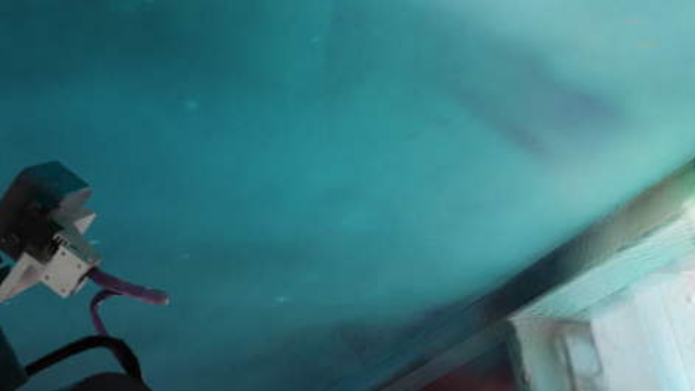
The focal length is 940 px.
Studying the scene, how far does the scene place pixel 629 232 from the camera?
3.403 ft

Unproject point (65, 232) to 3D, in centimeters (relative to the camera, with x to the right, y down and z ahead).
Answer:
(-12.8, 1.7, 42.6)

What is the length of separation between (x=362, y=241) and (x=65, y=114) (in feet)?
1.352

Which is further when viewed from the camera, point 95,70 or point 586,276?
point 586,276

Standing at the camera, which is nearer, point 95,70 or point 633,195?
point 95,70

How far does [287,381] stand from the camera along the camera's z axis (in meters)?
1.503

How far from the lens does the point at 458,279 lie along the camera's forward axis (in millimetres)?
1186

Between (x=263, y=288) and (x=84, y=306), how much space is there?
0.200 metres

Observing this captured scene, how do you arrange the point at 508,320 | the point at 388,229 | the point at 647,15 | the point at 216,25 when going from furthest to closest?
1. the point at 508,320
2. the point at 388,229
3. the point at 647,15
4. the point at 216,25

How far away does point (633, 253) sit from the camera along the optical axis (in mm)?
1078

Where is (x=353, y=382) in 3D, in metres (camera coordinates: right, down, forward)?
(0.010, 0.317, 1.585)

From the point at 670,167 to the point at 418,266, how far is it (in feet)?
1.012

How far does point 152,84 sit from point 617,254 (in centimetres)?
62.4

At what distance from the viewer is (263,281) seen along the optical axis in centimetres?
106.2

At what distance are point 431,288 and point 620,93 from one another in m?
0.465

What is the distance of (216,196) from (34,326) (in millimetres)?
356

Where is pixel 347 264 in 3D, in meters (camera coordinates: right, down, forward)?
(0.000, 0.079, 1.064)

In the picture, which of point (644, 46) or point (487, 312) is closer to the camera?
point (644, 46)

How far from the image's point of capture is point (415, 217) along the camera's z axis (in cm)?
97.3

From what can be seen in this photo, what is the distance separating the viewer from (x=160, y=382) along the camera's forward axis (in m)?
1.374

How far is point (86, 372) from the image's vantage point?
1.260 meters

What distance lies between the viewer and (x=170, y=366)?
4.289ft

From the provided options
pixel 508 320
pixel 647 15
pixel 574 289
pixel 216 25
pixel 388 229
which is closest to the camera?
pixel 216 25
